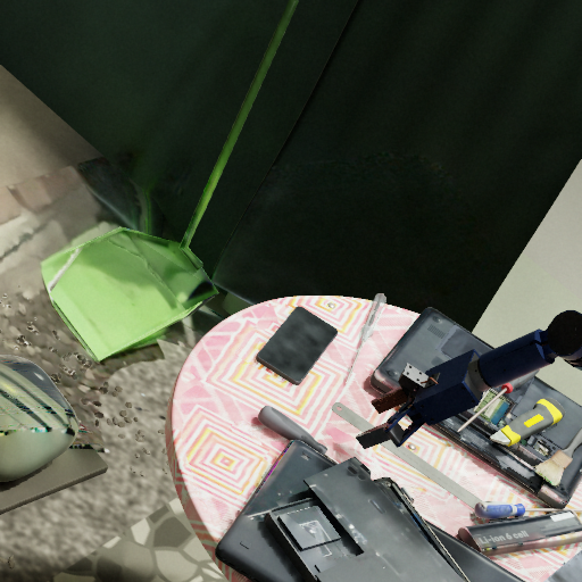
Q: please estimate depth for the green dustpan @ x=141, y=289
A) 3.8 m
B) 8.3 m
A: A
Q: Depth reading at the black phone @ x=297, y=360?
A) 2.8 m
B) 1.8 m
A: A
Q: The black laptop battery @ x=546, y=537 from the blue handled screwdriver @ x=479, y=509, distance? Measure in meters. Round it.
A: 0.1 m
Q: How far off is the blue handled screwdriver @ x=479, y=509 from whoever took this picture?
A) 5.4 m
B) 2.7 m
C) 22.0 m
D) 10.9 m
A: B
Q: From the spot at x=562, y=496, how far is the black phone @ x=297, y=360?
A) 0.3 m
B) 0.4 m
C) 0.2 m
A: B
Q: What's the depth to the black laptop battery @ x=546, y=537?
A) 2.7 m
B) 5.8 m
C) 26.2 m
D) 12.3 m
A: A
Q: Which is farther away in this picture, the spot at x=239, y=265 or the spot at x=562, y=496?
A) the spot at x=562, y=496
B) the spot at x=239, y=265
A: B
